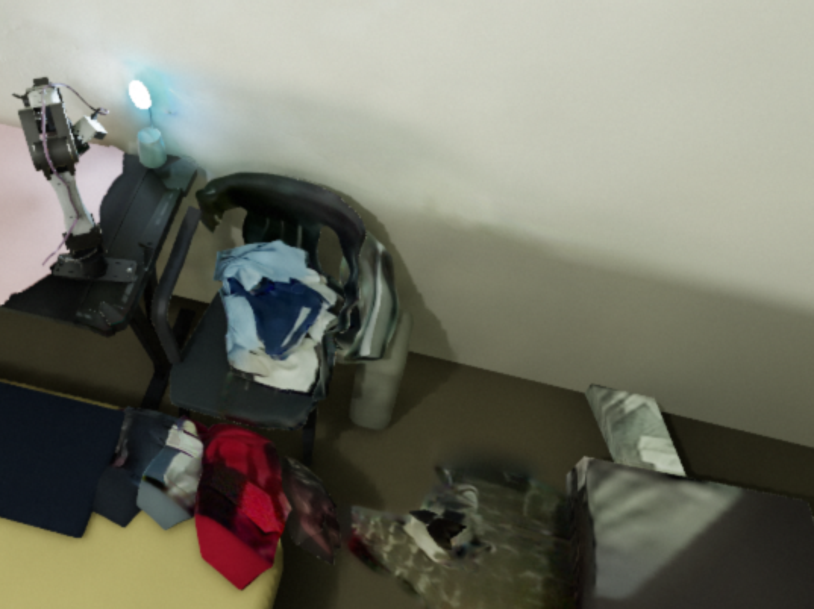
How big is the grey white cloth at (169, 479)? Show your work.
True size ≈ 30.6 cm
Edge pixels: (161, 527), (180, 416)
Size in the image = √((180 - 161)² + (527 - 416)²) = 113 px
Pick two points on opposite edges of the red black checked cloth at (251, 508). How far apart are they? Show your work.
True size ≈ 24.0 cm
Edge pixels: (194, 500), (287, 514)
Size in the image = √((287 - 194)² + (514 - 500)²) = 94 px
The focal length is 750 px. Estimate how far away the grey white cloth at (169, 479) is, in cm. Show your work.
Depth = focal length × true size / size in the image = 750 × 30.6 / 113 = 203.1 cm
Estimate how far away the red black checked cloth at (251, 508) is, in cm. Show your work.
Depth = focal length × true size / size in the image = 750 × 24.0 / 94 = 191.5 cm
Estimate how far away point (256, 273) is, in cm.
213.0
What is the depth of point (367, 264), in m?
2.17
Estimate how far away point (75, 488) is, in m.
1.92
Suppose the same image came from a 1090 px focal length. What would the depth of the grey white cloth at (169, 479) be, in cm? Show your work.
Depth = focal length × true size / size in the image = 1090 × 30.6 / 113 = 295.2 cm
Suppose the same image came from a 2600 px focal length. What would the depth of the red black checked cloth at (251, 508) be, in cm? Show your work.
Depth = focal length × true size / size in the image = 2600 × 24.0 / 94 = 663.8 cm
